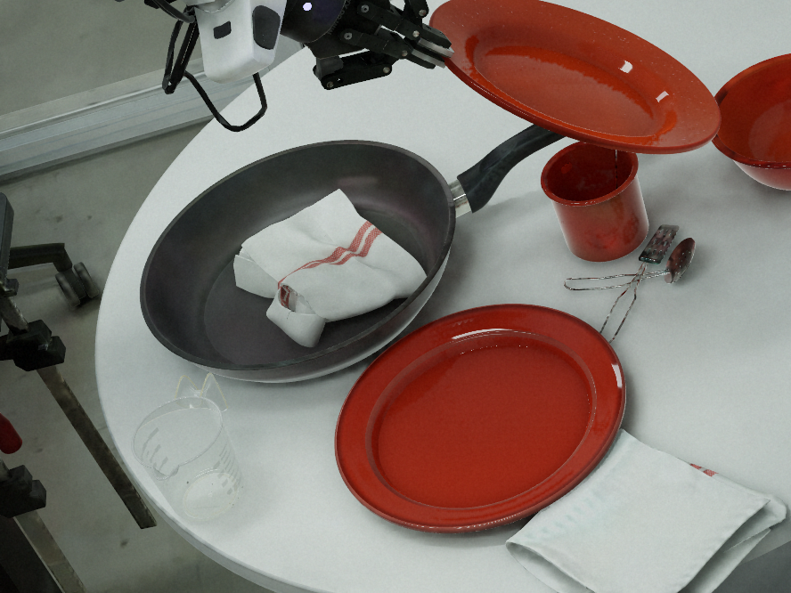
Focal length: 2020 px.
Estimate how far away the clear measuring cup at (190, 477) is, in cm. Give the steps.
Actual size ≈ 10.9 cm
Edges: (172, 399), (201, 521)
Size in the image = √((201 - 172)² + (521 - 399)²) = 125 px
Depth = focal length · actual size / size in the image = 2020 · 10.9 / 125 = 176.1 cm
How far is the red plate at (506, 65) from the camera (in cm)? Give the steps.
Actual size ≈ 25.8 cm
Edges: (429, 20), (719, 128)
Size in the image = √((719 - 429)² + (128 - 20)²) = 309 px
Depth = focal length · actual size / size in the image = 2020 · 25.8 / 309 = 168.7 cm
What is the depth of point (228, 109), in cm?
221.5
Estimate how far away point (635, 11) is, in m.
2.15
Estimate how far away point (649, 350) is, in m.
1.77
